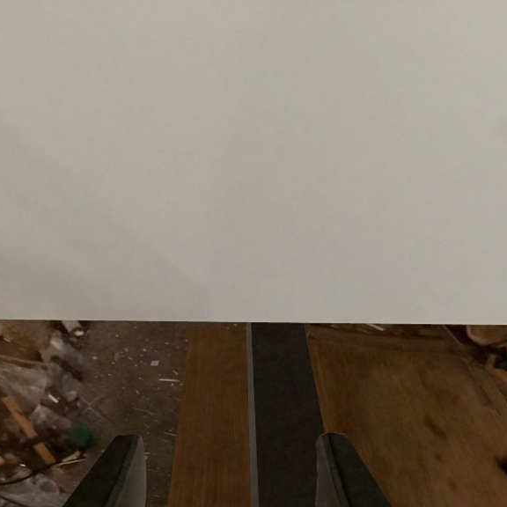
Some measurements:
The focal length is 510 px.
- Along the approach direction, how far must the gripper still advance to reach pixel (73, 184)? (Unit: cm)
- It's 2.4 cm.
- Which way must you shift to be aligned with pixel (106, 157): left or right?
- It's left for pixel (106, 157).
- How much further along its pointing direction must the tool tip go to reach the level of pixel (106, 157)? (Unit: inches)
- Pixel (106, 157) is 1.0 in ahead.
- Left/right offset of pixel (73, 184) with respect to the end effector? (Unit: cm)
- For pixel (73, 184): 3.0 cm left.
